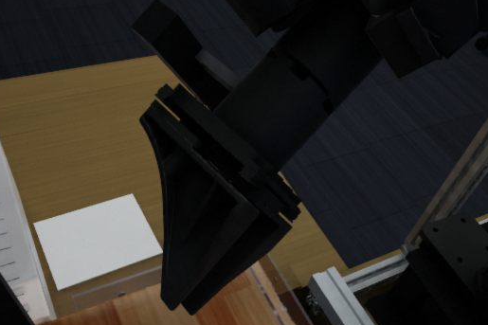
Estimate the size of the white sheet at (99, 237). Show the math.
Actual span ≈ 14.0 cm
Endpoints: (45, 257), (146, 220)
Apparent span = √((146 − 45)² + (257 − 220)²) = 108 px
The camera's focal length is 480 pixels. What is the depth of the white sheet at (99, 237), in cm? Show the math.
Distance from the camera = focal length × actual span / apparent span = 480 × 14.0 / 108 = 62.2 cm
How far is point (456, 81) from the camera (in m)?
1.833
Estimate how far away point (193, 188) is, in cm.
29.1
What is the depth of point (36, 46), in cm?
160.2
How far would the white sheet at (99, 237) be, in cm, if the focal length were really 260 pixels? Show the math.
Distance from the camera = focal length × actual span / apparent span = 260 × 14.0 / 108 = 33.7 cm
